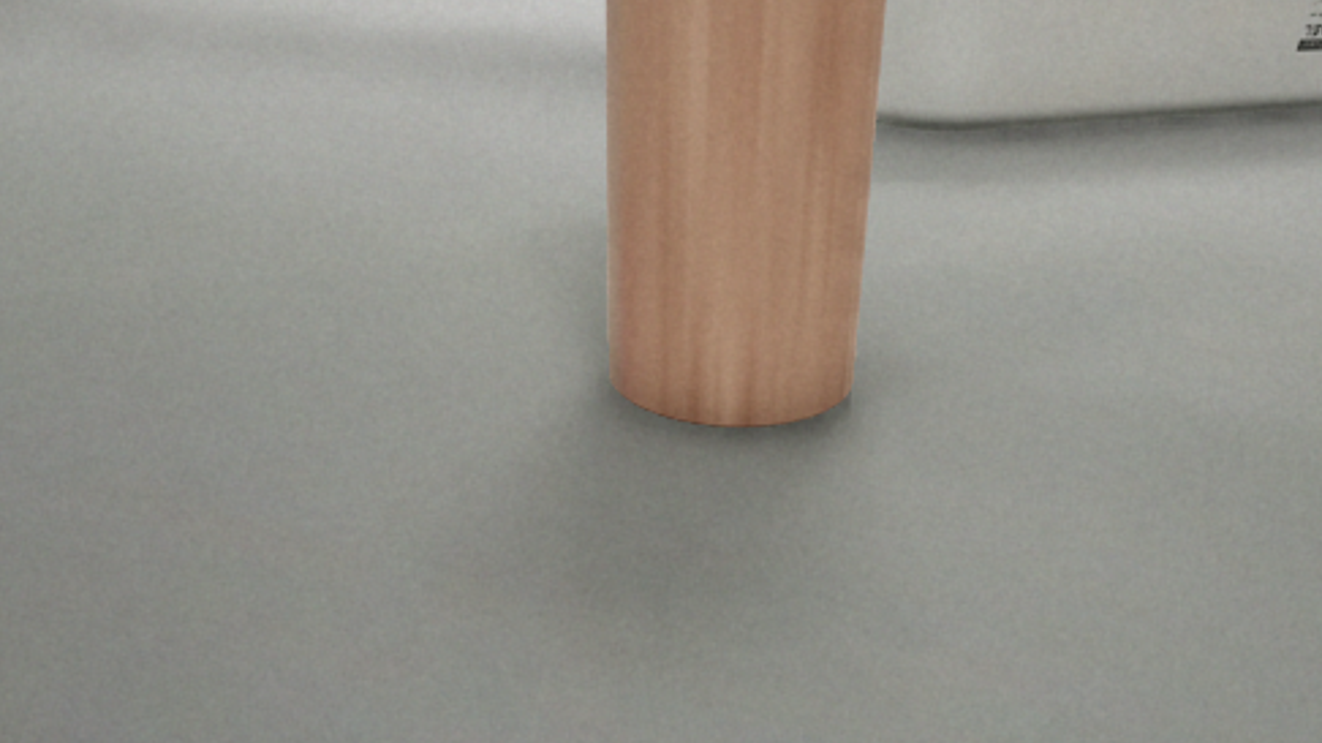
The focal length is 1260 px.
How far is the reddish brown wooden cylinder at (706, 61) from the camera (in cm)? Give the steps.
Physical size ≈ 4.2 cm
Edge pixels: (607, 61), (880, 61)
Size in the image = 880 - 607 = 273 px
Distance from the camera = focal length * physical size / size in the image = 1260 * 4.2 / 273 = 19.4 cm
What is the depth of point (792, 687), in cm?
14.8
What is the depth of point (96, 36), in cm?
45.8
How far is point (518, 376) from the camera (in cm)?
22.0
